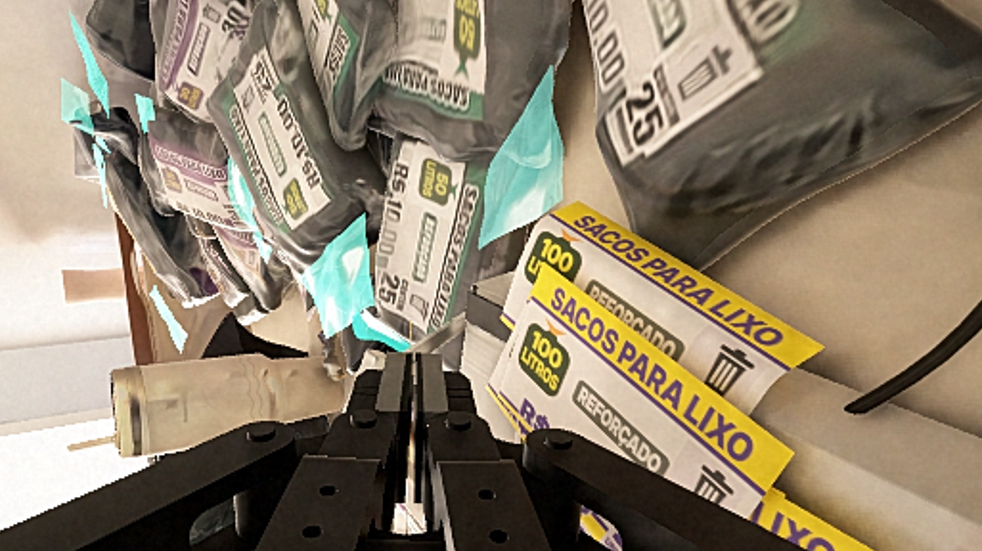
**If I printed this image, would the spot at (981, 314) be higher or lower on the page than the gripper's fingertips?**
higher

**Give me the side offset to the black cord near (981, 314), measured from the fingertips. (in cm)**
right 20.2

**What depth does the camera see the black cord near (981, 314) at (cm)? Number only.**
21.2

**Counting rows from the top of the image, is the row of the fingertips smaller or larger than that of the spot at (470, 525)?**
smaller

